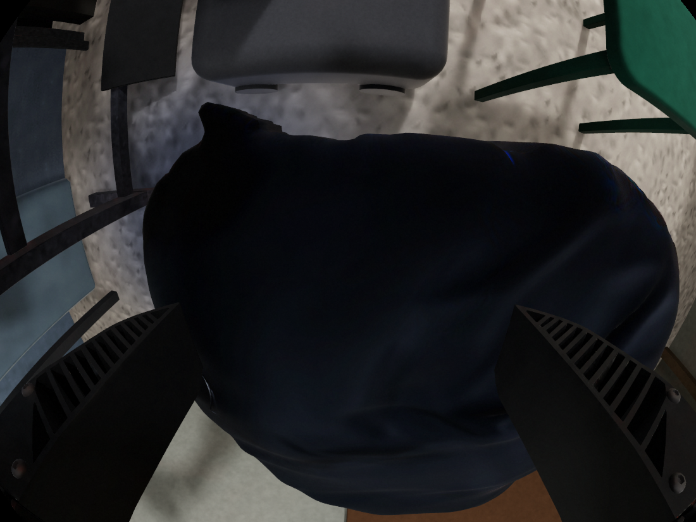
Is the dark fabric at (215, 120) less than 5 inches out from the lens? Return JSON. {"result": false}
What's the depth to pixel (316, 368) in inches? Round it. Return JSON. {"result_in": 5}
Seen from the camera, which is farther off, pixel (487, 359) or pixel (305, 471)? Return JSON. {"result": "pixel (305, 471)"}
